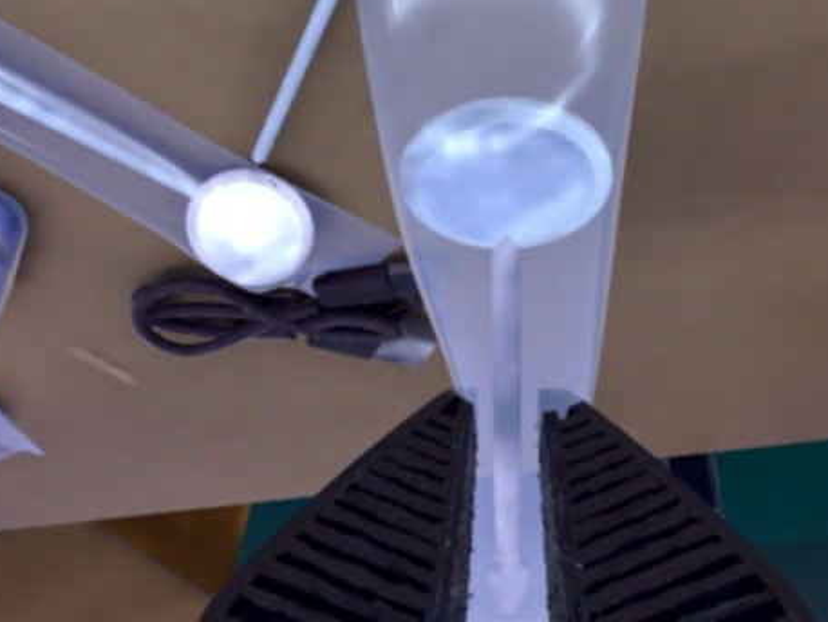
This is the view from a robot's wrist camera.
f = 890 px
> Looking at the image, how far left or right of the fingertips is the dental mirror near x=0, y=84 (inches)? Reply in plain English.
The side offset from the fingertips to the dental mirror near x=0, y=84 works out to 3.0 in to the left.
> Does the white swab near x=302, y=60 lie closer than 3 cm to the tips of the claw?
no
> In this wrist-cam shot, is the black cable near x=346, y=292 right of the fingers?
no
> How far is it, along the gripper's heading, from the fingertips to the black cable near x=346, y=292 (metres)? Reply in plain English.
Only counting the approach direction, the black cable near x=346, y=292 is forward of the fingertip plane by 0.041 m.
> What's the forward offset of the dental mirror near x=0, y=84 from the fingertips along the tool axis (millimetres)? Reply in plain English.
Depth-wise, along the approach, the dental mirror near x=0, y=84 lies in front of the fingers by 29 mm.
